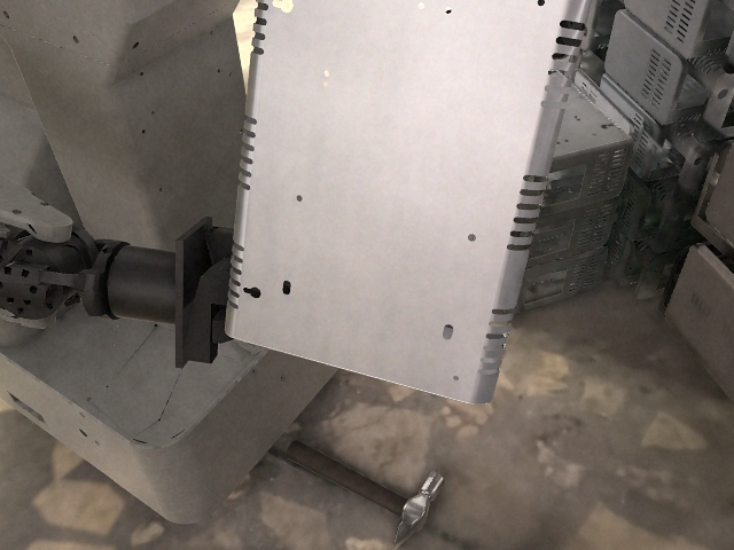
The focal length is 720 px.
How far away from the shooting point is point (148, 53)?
0.69 meters

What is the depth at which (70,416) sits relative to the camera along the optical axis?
90.8 centimetres

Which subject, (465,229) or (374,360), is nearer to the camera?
(465,229)

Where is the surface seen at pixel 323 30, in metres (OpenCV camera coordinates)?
(-0.024, -0.139, 0.405)

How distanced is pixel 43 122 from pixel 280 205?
0.49 m

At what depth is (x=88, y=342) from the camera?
93.3 cm

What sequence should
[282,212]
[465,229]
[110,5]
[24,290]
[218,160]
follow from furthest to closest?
[218,160] > [110,5] > [24,290] > [282,212] > [465,229]

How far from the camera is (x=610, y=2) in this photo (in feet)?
4.53

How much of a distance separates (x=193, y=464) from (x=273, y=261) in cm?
49.9

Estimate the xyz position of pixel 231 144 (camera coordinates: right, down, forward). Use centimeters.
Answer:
(-16.5, -15.8, 86.8)

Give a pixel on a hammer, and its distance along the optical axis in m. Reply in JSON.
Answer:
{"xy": [414, 518], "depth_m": 0.973}

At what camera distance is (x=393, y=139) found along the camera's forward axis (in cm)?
41.3

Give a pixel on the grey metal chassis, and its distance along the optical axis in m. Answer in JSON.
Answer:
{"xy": [373, 293], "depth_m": 0.447}

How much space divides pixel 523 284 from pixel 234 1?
2.268 feet

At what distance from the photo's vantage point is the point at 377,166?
42.1 centimetres

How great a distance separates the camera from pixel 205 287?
0.52 m

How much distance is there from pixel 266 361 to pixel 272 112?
54.1 centimetres

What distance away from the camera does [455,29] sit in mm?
386

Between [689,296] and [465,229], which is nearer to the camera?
[465,229]
